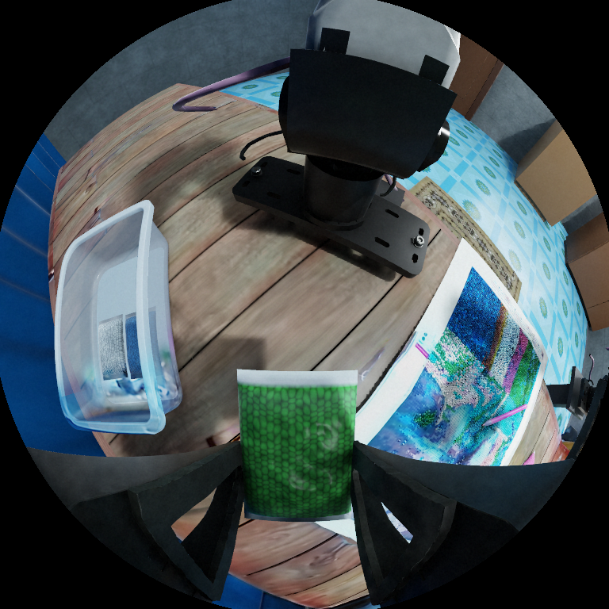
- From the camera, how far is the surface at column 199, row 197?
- 9.0 inches.
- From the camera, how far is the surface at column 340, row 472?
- 2.4 inches.
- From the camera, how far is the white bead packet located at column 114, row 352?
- 6.3 inches.
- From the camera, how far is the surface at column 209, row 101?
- 12.3 inches.
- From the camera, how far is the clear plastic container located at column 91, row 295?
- 7.1 inches.
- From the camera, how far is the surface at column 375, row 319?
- 7.9 inches.
